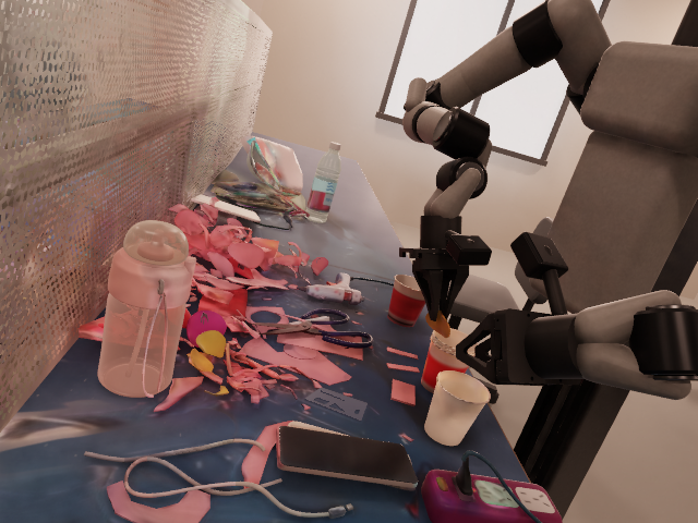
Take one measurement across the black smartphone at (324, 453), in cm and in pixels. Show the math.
Actual size ≈ 15.6 cm
Edges: (275, 446), (412, 466)
Size in pixels = √((412 − 275)² + (466 − 446)²) = 138 px
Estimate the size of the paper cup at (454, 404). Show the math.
Actual size ≈ 9.8 cm
Edges: (436, 441), (469, 375)
Size in pixels = √((469 − 436)² + (441 − 375)²) = 74 px
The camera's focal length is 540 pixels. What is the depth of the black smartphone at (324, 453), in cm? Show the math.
Depth = focal length × actual size / size in pixels = 540 × 15.6 / 138 = 61.0 cm
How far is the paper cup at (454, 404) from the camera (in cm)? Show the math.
Depth = focal length × actual size / size in pixels = 540 × 9.8 / 74 = 71.5 cm
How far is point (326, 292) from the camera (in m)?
1.017
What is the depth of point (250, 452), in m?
0.583
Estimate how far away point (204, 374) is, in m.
0.682
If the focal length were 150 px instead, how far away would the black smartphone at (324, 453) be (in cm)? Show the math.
Depth = focal length × actual size / size in pixels = 150 × 15.6 / 138 = 17.0 cm
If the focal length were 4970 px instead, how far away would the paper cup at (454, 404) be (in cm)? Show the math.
Depth = focal length × actual size / size in pixels = 4970 × 9.8 / 74 = 658.2 cm
